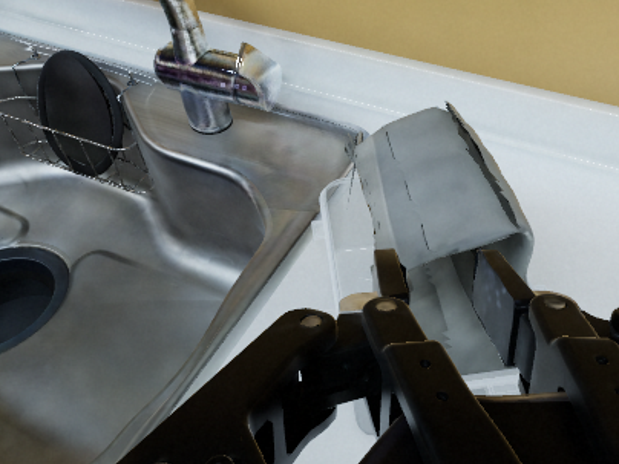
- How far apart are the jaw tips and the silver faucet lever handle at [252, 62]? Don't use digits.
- Thirty-three centimetres
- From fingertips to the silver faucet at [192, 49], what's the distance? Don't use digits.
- Forty-two centimetres
